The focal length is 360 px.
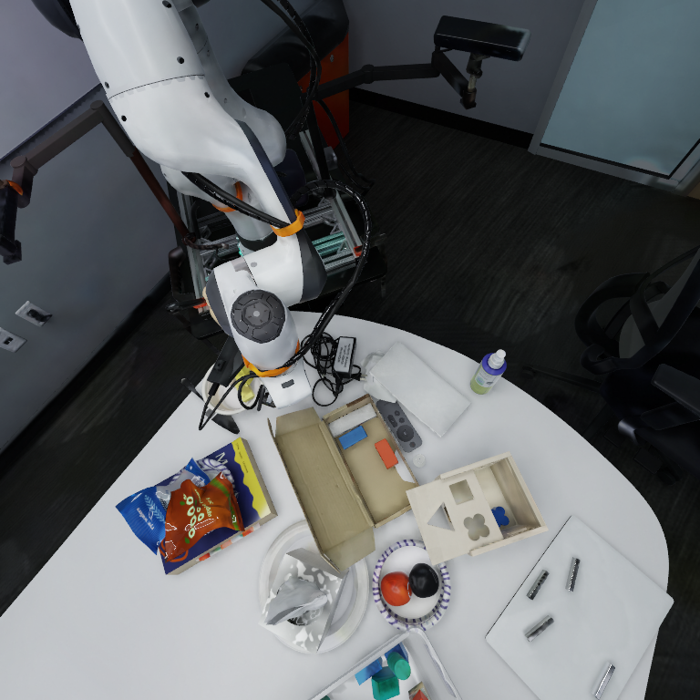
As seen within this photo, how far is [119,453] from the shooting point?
1.714m

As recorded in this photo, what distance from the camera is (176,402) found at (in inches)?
70.64

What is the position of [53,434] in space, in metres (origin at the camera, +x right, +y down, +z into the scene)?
(-1.472, 0.418, 1.792)

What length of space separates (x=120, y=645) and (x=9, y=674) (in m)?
0.232

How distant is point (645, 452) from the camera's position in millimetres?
1068

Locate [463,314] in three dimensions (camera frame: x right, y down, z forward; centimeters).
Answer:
(57.5, -17.8, 183.0)

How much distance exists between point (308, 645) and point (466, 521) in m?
0.373

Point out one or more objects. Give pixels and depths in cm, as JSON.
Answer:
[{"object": "wooden shape sorter cube", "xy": [488, 478], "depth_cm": 78.5}, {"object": "chair", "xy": [649, 375], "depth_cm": 108.0}, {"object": "cardboard box", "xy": [312, 468], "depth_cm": 76.2}, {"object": "dark grey remote", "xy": [399, 425], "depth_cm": 85.1}, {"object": "white board", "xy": [575, 660], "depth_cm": 64.7}]

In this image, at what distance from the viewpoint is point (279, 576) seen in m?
0.639

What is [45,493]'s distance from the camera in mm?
1671

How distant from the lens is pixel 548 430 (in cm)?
81.9

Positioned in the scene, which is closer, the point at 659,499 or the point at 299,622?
the point at 299,622

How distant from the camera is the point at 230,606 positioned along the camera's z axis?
0.741 m

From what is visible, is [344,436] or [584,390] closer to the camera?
[344,436]

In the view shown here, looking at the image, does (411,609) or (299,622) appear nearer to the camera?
(299,622)

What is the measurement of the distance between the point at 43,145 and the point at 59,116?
872mm

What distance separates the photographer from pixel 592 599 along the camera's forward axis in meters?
0.680

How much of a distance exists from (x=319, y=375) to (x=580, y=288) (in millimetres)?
1579
